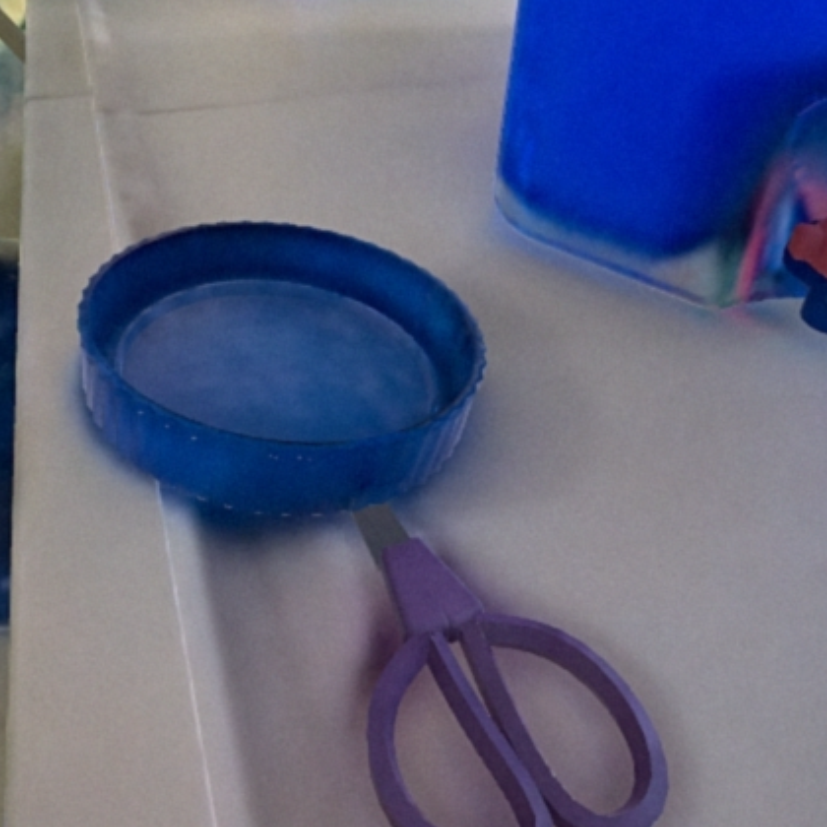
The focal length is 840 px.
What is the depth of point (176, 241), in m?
0.282
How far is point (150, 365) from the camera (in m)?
0.255
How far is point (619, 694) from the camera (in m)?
0.175
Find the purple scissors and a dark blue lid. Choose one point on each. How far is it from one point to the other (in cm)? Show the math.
Purple scissors: at (428, 638), depth ~ 18.5 cm
Dark blue lid: at (339, 422), depth ~ 24.3 cm
Offset across the image ~ 4.3 cm
Depth offset = 24.3 - 18.5 = 5.8 cm
Distance = sqrt(offset across the image**2 + depth offset**2) = sqrt(4.3**2 + 5.8**2) = 7.2 cm
